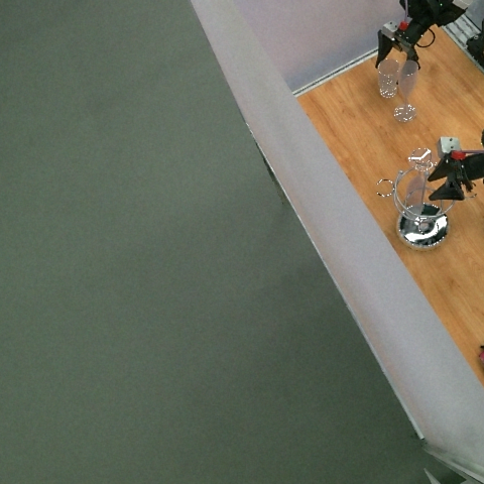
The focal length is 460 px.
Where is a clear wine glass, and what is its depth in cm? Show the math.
Pixel: (389, 91)
Opposite edges: (388, 58), (388, 97)
Size in pixels = 97 − 58 = 39 px
True size ≈ 12.6 cm
Distance = focal length × true size ÷ size in pixels = 460 × 12.6 ÷ 39 = 148.6 cm
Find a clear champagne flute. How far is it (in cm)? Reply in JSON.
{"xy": [405, 67], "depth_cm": 133.5}
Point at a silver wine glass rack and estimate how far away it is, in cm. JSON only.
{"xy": [414, 232], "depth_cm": 132.1}
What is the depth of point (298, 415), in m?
1.949
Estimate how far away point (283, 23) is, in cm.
140.7
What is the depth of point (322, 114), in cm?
156.2
